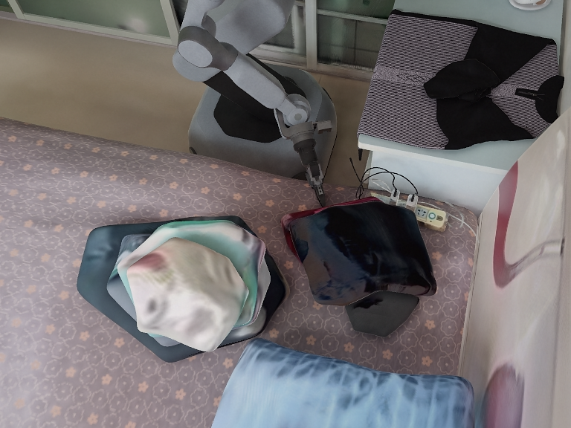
> the depth at the folded cream garment at <200, 304>, in metres?
~1.36m
> What's the z-distance of the dark folded cloth at <350, 247> from the camera, in metres?
~1.58m
> How far back from the lens is pixel <123, 105>, in metres?
~2.62m
> I'm checking: the pale yellow power strip at <425, 216> further than 4m from the camera? True or false?
False
> Pixel <163, 117> and the black grey sweater at <427, 96>: which of them is farther from the lens?
Pixel <163, 117>
> Could you figure out which of pixel <320, 13> and pixel <534, 117> is farther away?
Pixel <320, 13>
> Estimate the true distance between the folded cream garment at <200, 304> and the black grey sweater at <427, 96>. Use metres.
~0.85m
> Could you estimate how far pixel <381, 270> is from the camera, in metres?
~1.53m
